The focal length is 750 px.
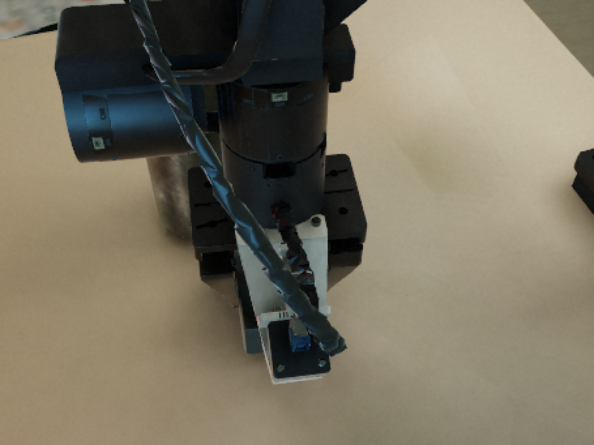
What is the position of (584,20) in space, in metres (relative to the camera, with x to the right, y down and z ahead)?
(0.778, -0.547, 2.037)

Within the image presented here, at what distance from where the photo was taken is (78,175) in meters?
0.617

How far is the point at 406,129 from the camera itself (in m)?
0.653

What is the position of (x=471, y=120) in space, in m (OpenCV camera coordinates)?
(0.154, -0.090, 0.661)

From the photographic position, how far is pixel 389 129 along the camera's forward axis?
65.3 centimetres

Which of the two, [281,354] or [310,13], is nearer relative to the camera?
[310,13]

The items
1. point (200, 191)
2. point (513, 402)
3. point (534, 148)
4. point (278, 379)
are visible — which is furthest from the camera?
point (534, 148)

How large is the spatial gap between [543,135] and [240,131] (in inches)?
14.52

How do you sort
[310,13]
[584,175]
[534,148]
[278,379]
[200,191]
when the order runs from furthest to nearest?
[534,148]
[584,175]
[200,191]
[278,379]
[310,13]

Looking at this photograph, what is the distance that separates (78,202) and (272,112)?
0.290 metres

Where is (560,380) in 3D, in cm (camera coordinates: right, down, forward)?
(17.6, 10.5, 49.2)

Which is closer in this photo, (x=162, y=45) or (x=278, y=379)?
(x=162, y=45)

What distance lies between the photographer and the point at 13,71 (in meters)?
0.705

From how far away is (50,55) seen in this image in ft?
2.363

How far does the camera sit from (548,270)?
553 mm

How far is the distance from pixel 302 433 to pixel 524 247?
0.228m

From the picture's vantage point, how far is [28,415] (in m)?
0.477

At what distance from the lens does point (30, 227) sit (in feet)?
1.903

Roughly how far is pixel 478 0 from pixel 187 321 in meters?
0.476

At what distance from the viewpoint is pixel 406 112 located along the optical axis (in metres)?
0.668

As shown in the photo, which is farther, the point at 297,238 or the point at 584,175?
the point at 584,175

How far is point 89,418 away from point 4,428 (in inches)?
2.06

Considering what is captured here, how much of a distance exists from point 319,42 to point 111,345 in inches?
11.41
